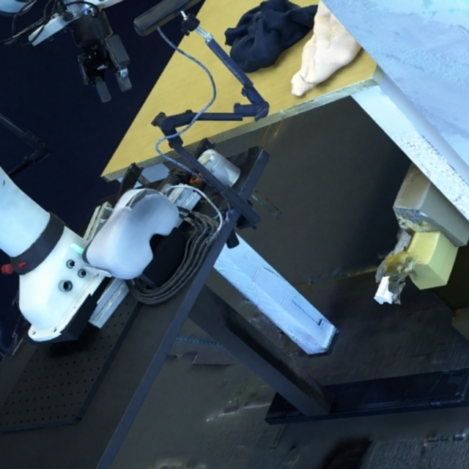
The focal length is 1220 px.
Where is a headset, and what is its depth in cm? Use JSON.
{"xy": [131, 252], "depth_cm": 226.4}
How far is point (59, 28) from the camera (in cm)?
227.7
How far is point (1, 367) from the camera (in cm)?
260.5
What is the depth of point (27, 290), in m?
2.35
